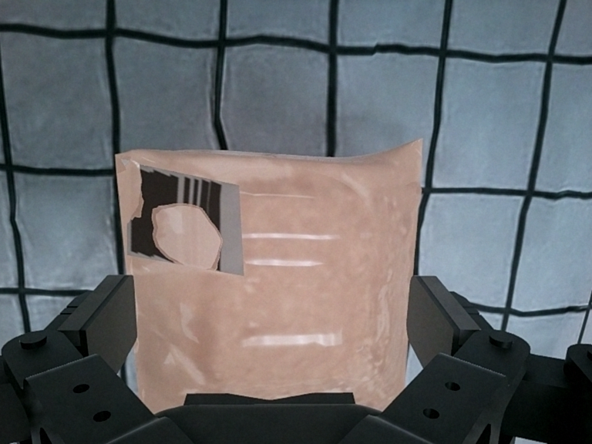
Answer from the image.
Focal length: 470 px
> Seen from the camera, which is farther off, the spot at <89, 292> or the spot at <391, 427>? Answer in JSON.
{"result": "spot at <89, 292>"}
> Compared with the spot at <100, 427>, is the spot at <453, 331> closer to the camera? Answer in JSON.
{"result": false}
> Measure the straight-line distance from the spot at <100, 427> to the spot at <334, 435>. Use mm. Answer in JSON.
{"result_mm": 36}
